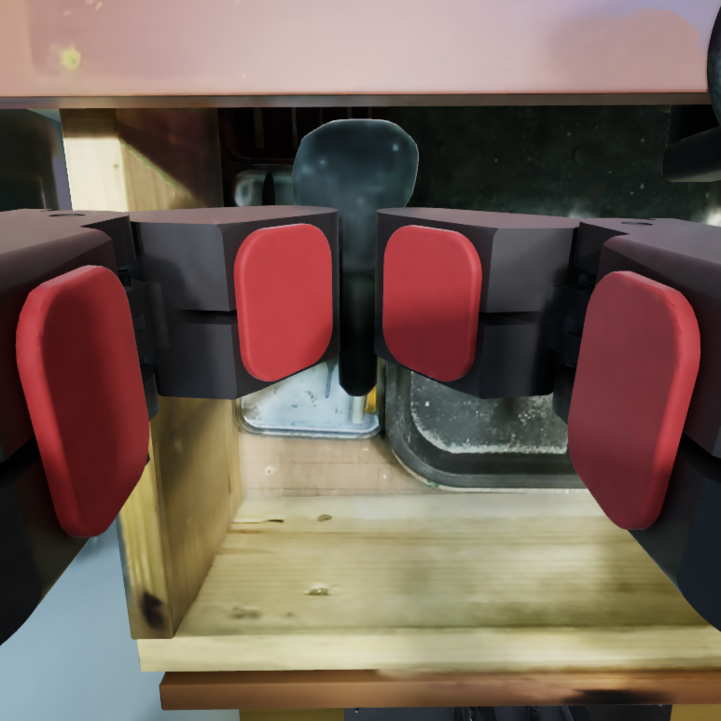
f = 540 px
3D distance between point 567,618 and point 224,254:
11 inches.
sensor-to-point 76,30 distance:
7 inches.
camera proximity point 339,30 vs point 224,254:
Point 224,254.
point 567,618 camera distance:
11 inches.
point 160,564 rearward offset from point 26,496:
8 inches.
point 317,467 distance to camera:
17 inches.
